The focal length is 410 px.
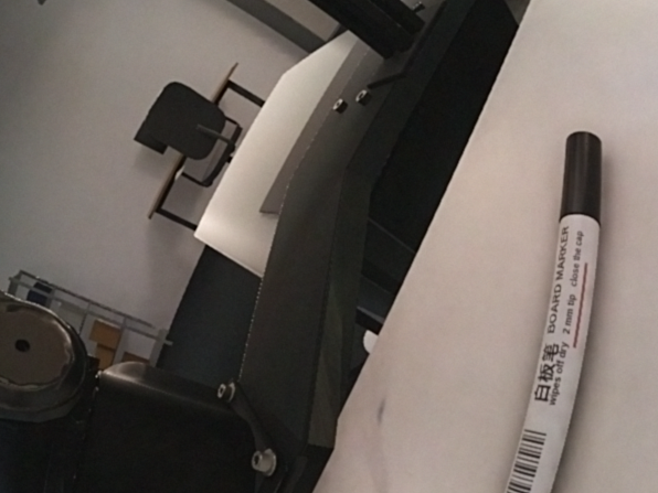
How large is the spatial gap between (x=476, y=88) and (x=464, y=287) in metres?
0.227

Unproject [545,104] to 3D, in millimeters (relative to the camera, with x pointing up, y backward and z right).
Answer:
(69, -161, 96)

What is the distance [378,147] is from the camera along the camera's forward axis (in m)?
0.259

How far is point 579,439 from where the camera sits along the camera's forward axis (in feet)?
0.294

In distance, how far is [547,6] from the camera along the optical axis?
0.191 metres

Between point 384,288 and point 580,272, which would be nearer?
point 580,272

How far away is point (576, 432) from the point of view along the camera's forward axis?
9.1cm

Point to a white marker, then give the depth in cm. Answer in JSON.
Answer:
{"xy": [571, 287], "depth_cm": 10.2}

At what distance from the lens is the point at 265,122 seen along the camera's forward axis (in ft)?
2.361

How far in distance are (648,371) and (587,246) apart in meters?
0.042

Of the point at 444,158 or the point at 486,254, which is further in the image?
the point at 444,158

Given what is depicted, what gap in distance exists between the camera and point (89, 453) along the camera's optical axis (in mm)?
128

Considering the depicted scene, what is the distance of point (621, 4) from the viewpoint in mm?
143

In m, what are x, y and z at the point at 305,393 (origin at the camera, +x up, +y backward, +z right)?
(-0.068, -0.180, -0.012)

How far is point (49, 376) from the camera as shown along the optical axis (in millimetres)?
124

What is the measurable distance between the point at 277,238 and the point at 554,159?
7.84 inches

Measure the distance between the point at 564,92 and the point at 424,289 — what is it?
0.370 ft

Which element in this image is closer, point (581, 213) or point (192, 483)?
point (581, 213)
